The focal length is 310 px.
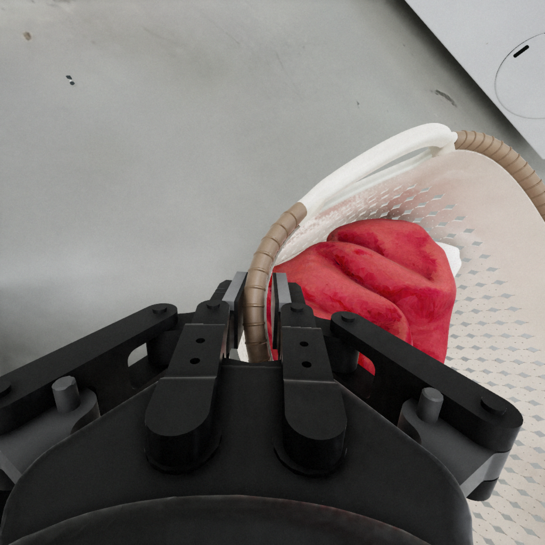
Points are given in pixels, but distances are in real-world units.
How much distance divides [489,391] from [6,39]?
0.451 meters

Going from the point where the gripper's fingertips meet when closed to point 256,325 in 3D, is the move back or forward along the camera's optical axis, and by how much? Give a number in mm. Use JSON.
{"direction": "back", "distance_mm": 29}

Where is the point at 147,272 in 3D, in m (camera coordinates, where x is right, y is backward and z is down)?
(-0.123, -0.304, 0.000)

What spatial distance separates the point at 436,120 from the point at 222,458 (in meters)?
0.531

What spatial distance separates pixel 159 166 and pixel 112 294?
0.138 metres

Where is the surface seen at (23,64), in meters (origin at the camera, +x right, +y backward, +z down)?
(-0.237, -0.294, -0.198)

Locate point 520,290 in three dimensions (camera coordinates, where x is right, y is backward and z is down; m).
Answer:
(0.194, -0.241, 0.014)

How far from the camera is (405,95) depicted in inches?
17.24

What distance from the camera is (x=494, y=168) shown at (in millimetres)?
203

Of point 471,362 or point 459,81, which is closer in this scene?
point 471,362

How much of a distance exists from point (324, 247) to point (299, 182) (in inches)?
5.75

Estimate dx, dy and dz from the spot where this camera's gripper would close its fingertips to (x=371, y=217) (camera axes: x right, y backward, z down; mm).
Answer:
(100, -137, -63)

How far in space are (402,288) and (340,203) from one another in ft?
0.280

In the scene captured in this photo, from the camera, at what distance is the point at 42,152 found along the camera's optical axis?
289mm

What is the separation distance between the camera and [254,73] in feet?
1.208

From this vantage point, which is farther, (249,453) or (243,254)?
(243,254)

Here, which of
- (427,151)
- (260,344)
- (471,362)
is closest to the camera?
(260,344)

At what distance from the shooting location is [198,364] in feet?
0.248

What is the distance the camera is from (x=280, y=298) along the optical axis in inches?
4.97

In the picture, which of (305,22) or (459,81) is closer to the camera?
(305,22)

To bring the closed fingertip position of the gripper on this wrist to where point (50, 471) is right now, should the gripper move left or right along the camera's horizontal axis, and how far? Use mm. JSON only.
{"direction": "left", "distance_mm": 33}

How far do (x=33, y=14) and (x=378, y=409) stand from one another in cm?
44.9

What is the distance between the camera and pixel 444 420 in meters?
0.078

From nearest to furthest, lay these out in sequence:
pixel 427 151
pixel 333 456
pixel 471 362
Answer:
pixel 333 456 < pixel 427 151 < pixel 471 362

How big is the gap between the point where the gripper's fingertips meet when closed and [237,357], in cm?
18.5

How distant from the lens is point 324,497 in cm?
5.3

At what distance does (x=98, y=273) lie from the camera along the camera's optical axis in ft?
0.953
